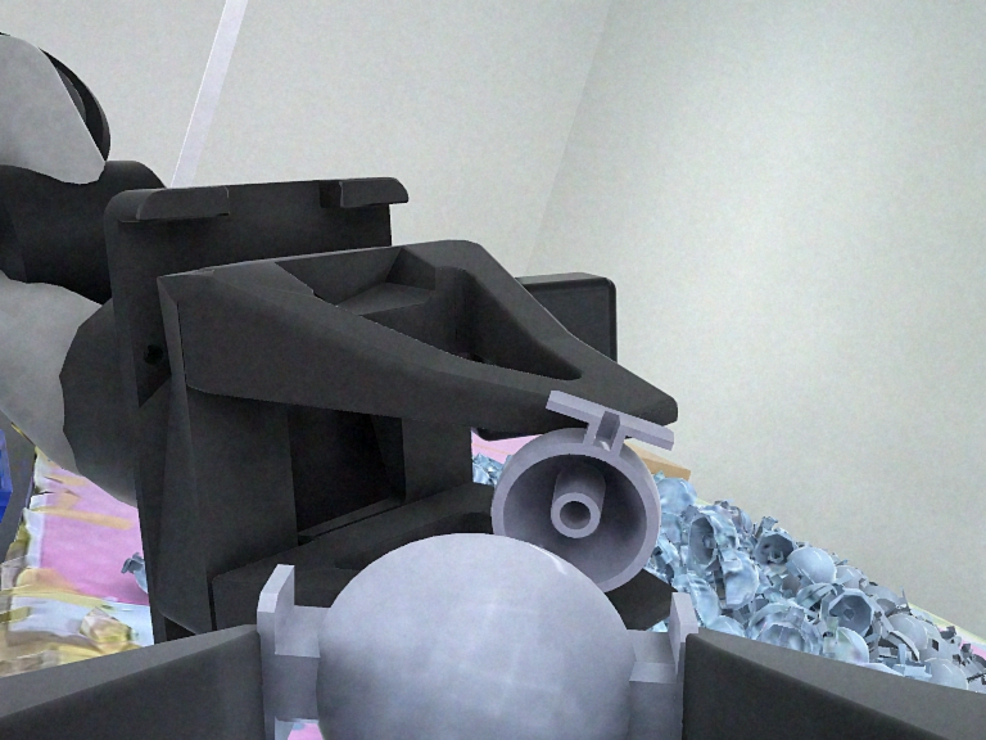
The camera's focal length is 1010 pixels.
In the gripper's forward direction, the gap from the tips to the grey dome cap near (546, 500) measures 3 inches.
